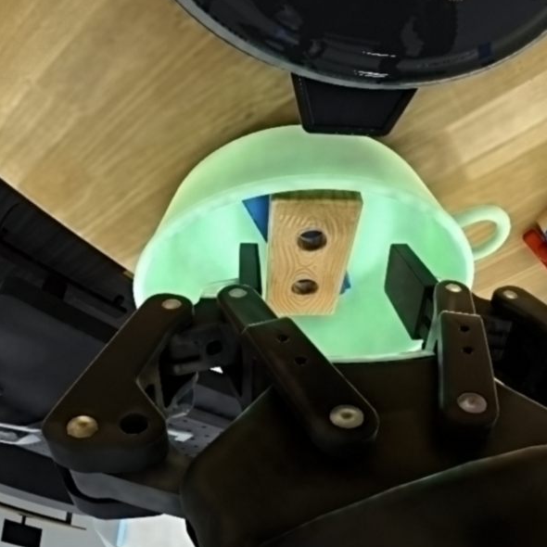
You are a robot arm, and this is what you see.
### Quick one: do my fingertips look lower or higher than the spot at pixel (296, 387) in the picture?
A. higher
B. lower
A

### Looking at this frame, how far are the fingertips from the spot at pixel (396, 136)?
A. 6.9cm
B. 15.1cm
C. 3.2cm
A

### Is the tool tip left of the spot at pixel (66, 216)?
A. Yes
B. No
B

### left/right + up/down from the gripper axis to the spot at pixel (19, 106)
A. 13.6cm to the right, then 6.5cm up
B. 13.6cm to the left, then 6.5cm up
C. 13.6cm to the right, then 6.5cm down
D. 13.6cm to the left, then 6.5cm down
B

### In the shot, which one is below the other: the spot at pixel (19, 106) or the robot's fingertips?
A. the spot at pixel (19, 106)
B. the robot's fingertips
B

